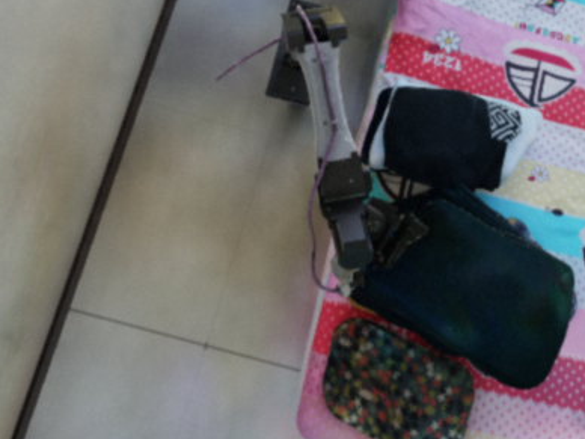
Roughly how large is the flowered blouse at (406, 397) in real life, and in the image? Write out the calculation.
Real size ≈ 31.7 cm
Opposite edges: (327, 359), (467, 427)
Size in pixels = √((467 - 327)² + (427 - 359)²) = 156 px
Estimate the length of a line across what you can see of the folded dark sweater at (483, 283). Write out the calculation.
Real size ≈ 24.2 cm
Opposite edges: (444, 343), (515, 235)
Size in pixels = √((515 - 444)² + (343 - 235)²) = 129 px
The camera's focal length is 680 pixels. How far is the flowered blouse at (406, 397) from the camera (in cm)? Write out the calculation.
Distance = focal length · real size / size in pixels = 680 · 31.7 / 156 = 138.2 cm
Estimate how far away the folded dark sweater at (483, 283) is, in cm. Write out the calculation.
Distance = focal length · real size / size in pixels = 680 · 24.2 / 129 = 127.6 cm
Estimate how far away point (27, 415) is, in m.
1.74
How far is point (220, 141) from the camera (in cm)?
194.3
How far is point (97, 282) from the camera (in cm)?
184.7
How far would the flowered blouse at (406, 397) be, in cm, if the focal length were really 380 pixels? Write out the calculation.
Distance = focal length · real size / size in pixels = 380 · 31.7 / 156 = 77.2 cm
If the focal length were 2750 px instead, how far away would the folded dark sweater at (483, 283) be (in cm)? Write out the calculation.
Distance = focal length · real size / size in pixels = 2750 · 24.2 / 129 = 515.9 cm
